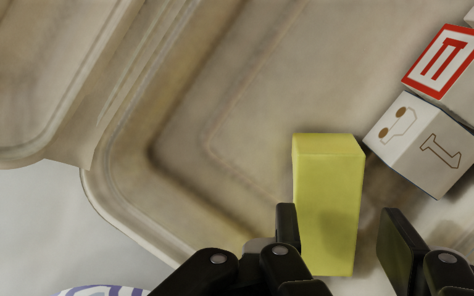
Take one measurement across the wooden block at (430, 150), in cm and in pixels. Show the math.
Actual span ≈ 4.1 cm
Opposite edges: (384, 113), (462, 175)
Span in pixels = √((462 − 384)² + (175 − 113)²) = 100 px
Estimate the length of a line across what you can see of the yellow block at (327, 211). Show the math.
Actual span ≈ 6.5 cm
Opposite edges: (327, 276), (328, 133)
Span in pixels = √((328 − 327)² + (276 − 133)²) = 143 px
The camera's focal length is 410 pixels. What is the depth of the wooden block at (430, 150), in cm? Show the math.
Depth = focal length × actual span ÷ span in pixels = 410 × 4.1 ÷ 100 = 16.8 cm
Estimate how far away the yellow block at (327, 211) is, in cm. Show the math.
Depth = focal length × actual span ÷ span in pixels = 410 × 6.5 ÷ 143 = 18.6 cm
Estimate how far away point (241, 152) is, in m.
0.20
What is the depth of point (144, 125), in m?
0.18
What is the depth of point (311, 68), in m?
0.19
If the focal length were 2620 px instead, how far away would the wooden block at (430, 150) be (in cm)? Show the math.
Depth = focal length × actual span ÷ span in pixels = 2620 × 4.1 ÷ 100 = 107.4 cm
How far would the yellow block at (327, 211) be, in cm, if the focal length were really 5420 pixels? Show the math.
Depth = focal length × actual span ÷ span in pixels = 5420 × 6.5 ÷ 143 = 246.4 cm
